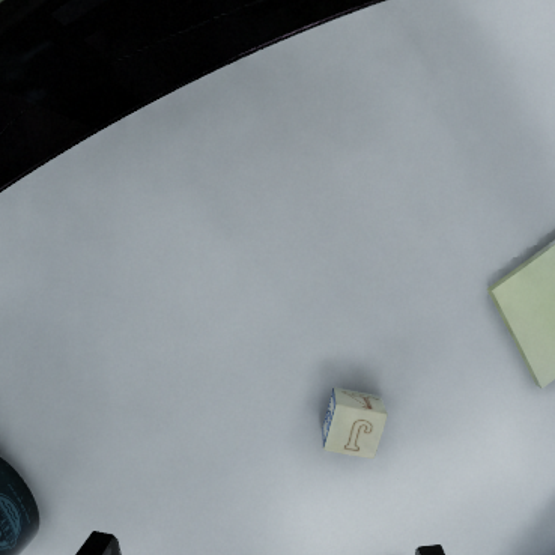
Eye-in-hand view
the yellow sticky notes near (543, 294) observed depth - 25.0 cm
fingertip-to-wooden letter cube near (352, 412) lateral offset - Right: 3.7 cm
gap fingertips point (548, 295) - 21.7 cm
fingertip-to-point (128, 268) lateral offset - Left: 9.7 cm
